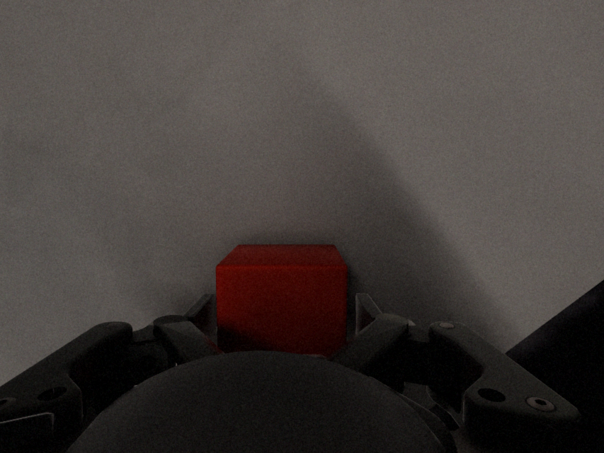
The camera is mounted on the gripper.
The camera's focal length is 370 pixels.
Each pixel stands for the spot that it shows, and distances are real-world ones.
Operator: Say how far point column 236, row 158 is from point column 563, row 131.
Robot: roughly 174 mm
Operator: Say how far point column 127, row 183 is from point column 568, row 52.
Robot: roughly 242 mm
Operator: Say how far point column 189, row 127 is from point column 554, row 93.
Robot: roughly 193 mm
